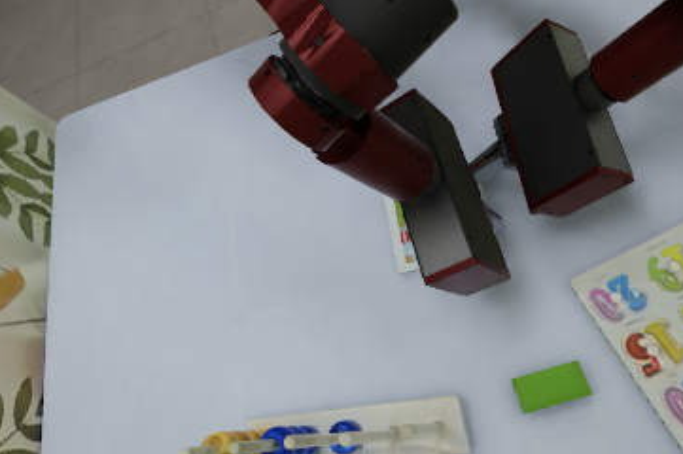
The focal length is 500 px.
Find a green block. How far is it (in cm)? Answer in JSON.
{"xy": [540, 384], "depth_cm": 43.5}
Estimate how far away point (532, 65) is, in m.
0.450
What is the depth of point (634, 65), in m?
0.366
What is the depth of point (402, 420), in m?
0.453
